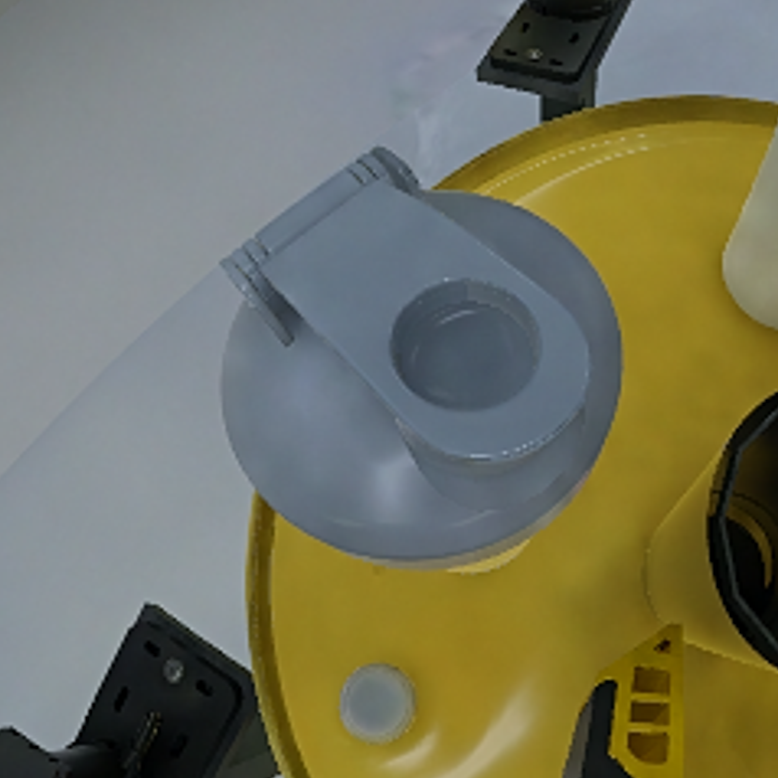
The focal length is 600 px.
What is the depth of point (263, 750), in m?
0.36
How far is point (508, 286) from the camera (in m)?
0.09
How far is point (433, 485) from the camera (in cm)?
11.1
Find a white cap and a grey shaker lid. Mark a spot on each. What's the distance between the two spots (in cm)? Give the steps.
White cap: pixel (367, 697), depth ≈ 24.4 cm
Grey shaker lid: pixel (459, 377), depth ≈ 9.8 cm
Difference across the image ≈ 14.9 cm
Depth difference = 24.4 − 9.8 = 14.6 cm
Distance = √(difference across the image² + depth difference²) = √(14.9² + 14.6²) = 20.9 cm
